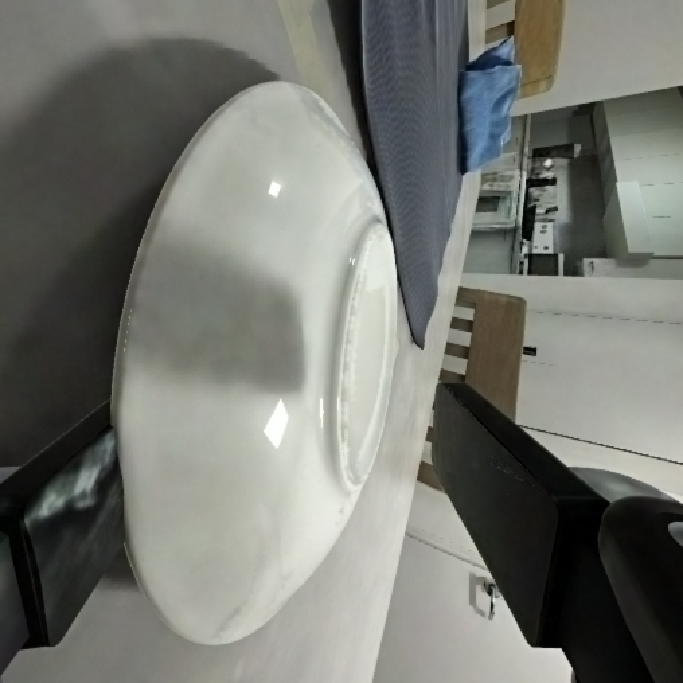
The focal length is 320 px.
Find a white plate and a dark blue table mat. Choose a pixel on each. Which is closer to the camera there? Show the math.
White plate: at (277, 354), depth ≈ 7.1 cm
Dark blue table mat: at (405, 35), depth ≈ 23.2 cm
Compare the depths: 7.1 < 23.2
Closer: white plate
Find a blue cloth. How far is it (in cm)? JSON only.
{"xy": [479, 128], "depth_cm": 45.0}
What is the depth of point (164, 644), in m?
0.103
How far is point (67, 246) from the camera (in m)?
0.070
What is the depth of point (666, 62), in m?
1.129
